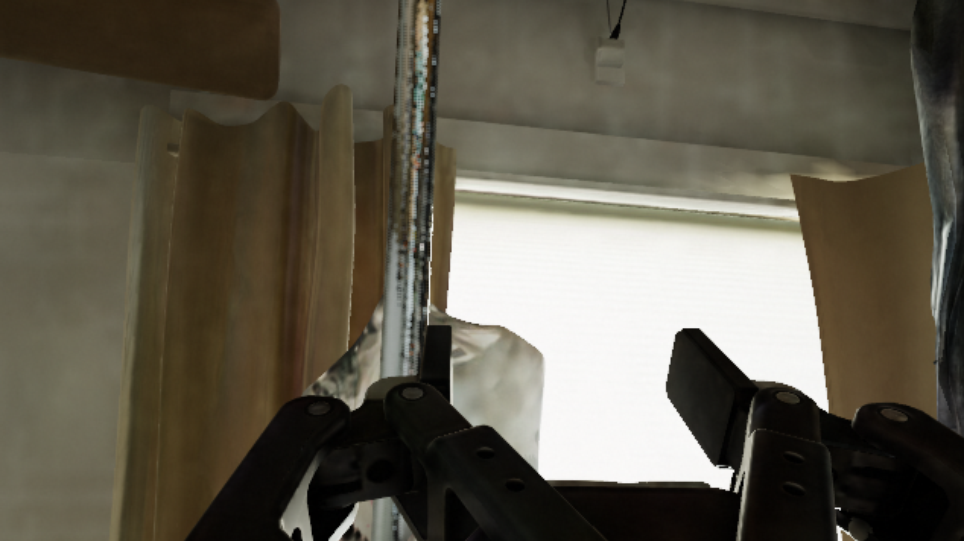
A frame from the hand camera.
Prompt: Is the closest approach of the TCP's axis to point (529, 424) within 5 cm? Write 1 for yes and 0 for no.
Response: 0

Prompt: Tell the distance of the fingers tips to the clothes rack at (420, 2). (Unit: centimeters)
Response: Approx. 25.6 cm.

Prompt: how far away is point (412, 291) from the camera in this shot
(Unit: centimeters)
Response: Approx. 30.1 cm.

Prompt: how far ahead along the gripper direction is point (513, 412)
(Unit: centimeters)
Response: Approx. 12.5 cm.

Prompt: I'd like to know the vertical offset, gripper frame, from my fingers' line to point (513, 412). (Unit: centimeters)
Response: 10.1 cm down.

